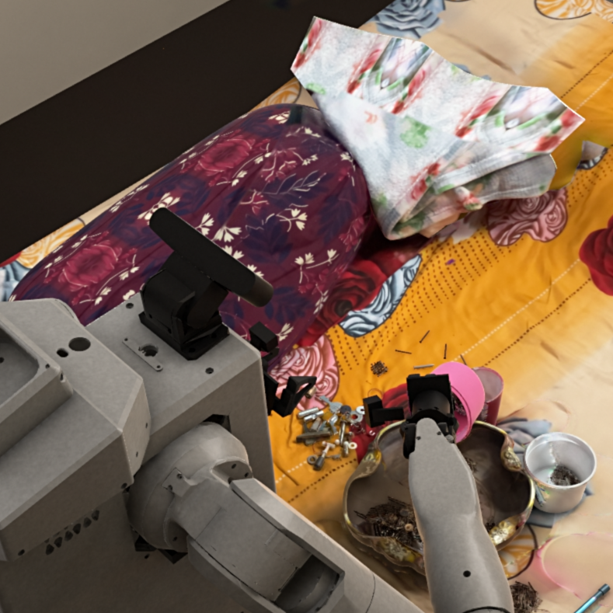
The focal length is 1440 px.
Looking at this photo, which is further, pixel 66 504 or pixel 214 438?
pixel 214 438

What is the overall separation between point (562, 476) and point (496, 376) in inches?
7.83

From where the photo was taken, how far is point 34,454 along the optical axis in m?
1.46

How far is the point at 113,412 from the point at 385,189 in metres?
1.30

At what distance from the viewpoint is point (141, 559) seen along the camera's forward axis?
1.69 m

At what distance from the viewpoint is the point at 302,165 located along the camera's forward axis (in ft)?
8.73

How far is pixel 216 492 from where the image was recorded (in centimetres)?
157.5

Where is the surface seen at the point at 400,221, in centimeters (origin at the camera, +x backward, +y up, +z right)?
(-268.3, 16.0, 17.6)

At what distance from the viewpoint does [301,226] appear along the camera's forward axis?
103.46 inches

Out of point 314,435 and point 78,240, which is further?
point 78,240

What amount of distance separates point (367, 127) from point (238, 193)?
0.955ft

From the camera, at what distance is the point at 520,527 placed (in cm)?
225.5

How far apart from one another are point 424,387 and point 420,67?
85.6 centimetres

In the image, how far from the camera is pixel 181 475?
5.210ft

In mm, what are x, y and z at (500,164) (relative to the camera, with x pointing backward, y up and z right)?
(-2671, 265, 361)

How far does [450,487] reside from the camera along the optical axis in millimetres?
1980

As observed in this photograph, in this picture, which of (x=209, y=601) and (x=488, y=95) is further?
(x=488, y=95)

